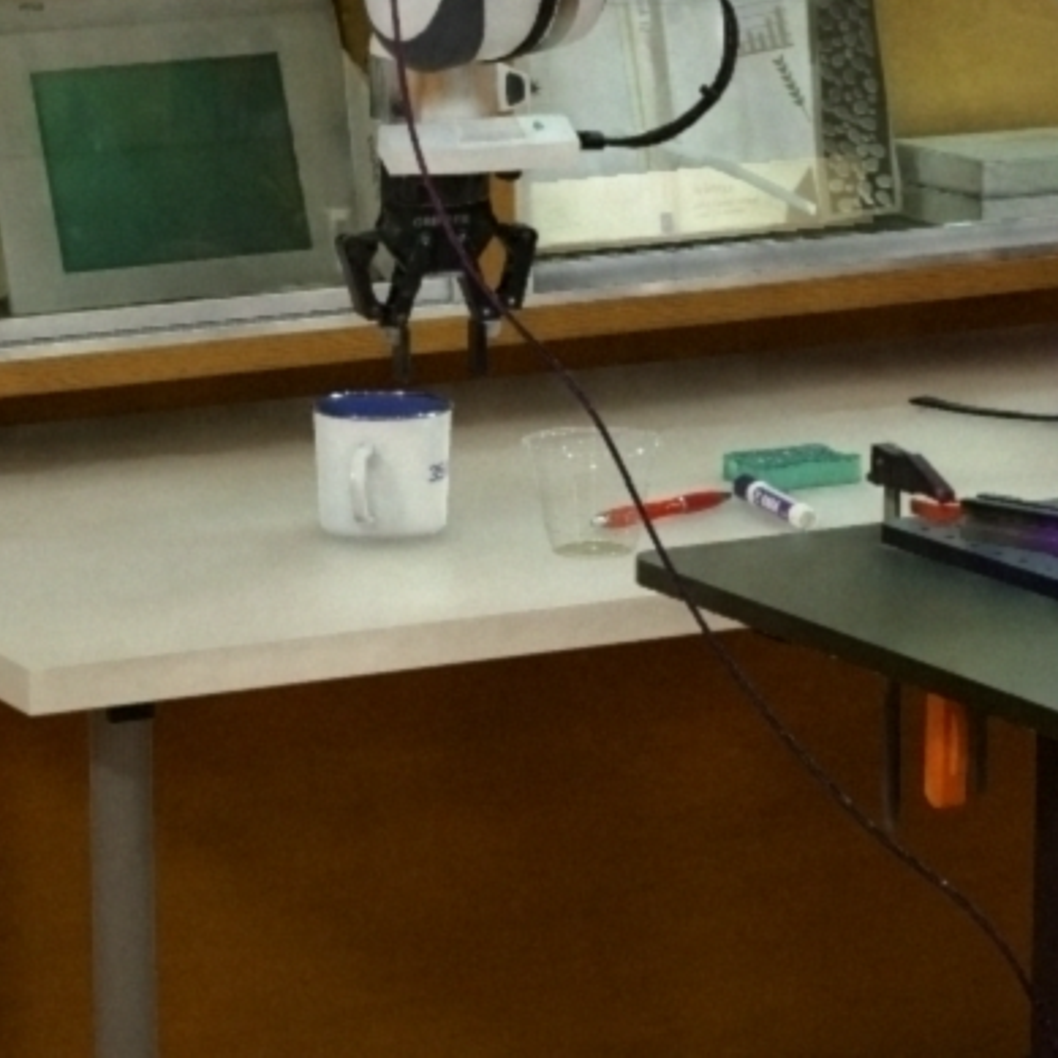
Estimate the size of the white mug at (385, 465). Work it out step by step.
Real size: about 8.9 cm
Edge pixels: (318, 465), (448, 465)
Apparent size = 448 - 318 = 130 px
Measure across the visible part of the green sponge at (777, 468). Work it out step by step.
Real size: about 9.9 cm
Edge pixels: (723, 474), (861, 460)
Apparent size = sqrt((861 - 723)^2 + (474 - 460)^2) = 139 px
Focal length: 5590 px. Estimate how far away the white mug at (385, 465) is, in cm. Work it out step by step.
Distance = focal length * real size / apparent size = 5590 * 8.9 / 130 = 382.7 cm
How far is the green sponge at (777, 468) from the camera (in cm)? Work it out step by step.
Distance = focal length * real size / apparent size = 5590 * 9.9 / 139 = 398.1 cm
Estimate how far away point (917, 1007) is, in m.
4.763
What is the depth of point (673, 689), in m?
4.605
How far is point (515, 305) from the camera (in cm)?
386.1
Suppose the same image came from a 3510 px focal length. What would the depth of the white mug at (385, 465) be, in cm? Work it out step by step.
Distance = focal length * real size / apparent size = 3510 * 8.9 / 130 = 240.3 cm
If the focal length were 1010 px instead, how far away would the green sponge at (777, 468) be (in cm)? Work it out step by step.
Distance = focal length * real size / apparent size = 1010 * 9.9 / 139 = 71.9 cm
